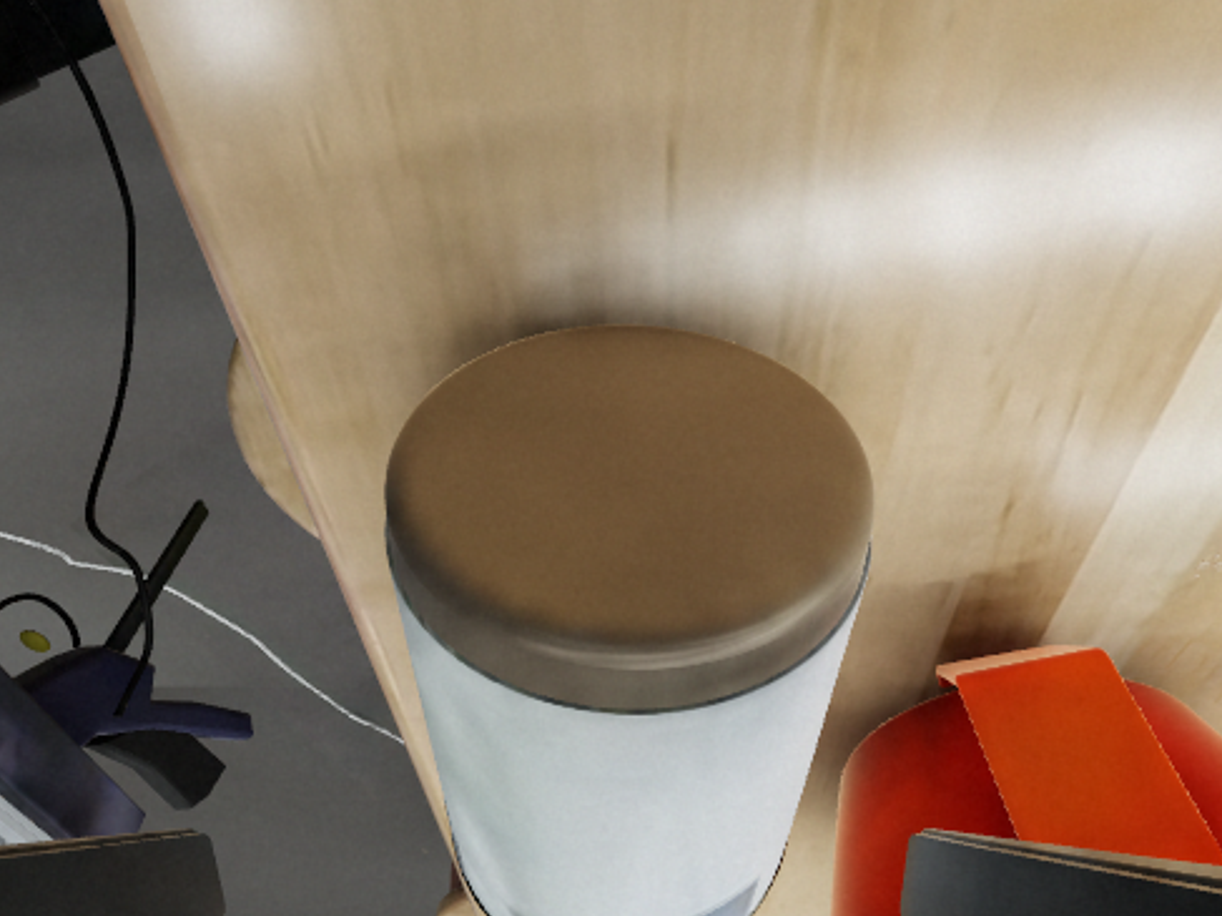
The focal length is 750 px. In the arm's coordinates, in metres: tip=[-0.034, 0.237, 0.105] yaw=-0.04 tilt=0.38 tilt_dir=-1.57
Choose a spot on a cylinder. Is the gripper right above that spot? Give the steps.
Cylinder: pixel (573, 663)
Going straight down, the gripper lands at: (568, 763)
Error right in the image ≈ 0.002 m
Error up in the image ≈ 0.019 m
Image right, in the arm's axes = (cos(yaw), sin(yaw)) = (cos(-0.04), sin(-0.04)) = (0.999, -0.040)
Image up, in the arm's axes = (-sin(yaw), cos(yaw)) = (0.040, 0.999)
Move = error right × image right + error up × image up = 0.002 × (0.999, -0.040) + 0.019 × (0.040, 0.999) = (0.003, 0.019) m
New position = tip + move = (-0.034, 0.237) + (0.003, 0.019) = (-0.031, 0.256) m
Length of the move = √(0.003² + 0.019²) = 0.019 m
Lined up (within 0.02 m)? 0.019 < 0.02, so yes
